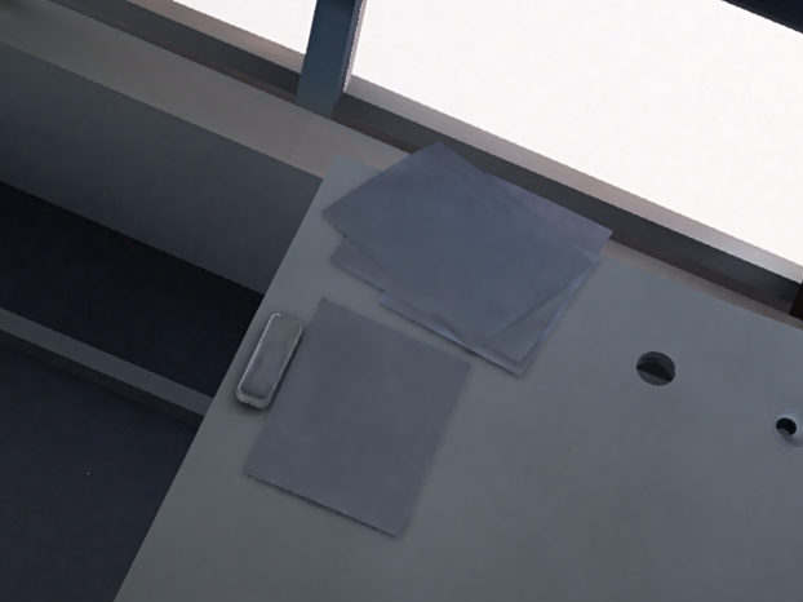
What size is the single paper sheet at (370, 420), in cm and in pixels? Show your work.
Real span ≈ 20.9 cm
Edges: (282, 384), (436, 448)
Span in the image = √((436 − 282)² + (448 − 384)²) = 167 px
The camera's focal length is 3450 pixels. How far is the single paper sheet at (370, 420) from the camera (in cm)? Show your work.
Depth = focal length × real span ÷ span in the image = 3450 × 20.9 ÷ 167 = 431.8 cm
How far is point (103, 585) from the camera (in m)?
4.959
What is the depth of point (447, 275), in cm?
446.6
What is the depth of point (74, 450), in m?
5.076
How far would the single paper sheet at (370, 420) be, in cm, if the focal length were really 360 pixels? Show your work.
Depth = focal length × real span ÷ span in the image = 360 × 20.9 ÷ 167 = 45.1 cm
